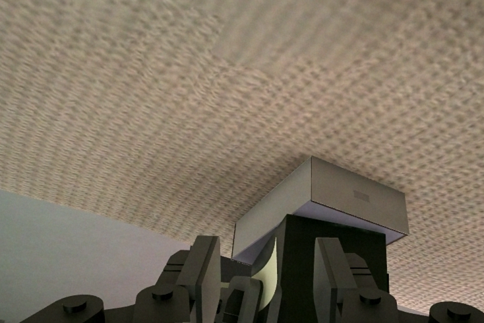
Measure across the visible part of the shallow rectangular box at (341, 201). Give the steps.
Physical size ~ 14.2 cm
Endpoints: (243, 216), (403, 192)
Size in pixels = sqrt((403 - 243)**2 + (216 - 192)**2) = 162 px
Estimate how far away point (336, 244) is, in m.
0.15
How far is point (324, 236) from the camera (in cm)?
37.2
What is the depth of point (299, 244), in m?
0.36
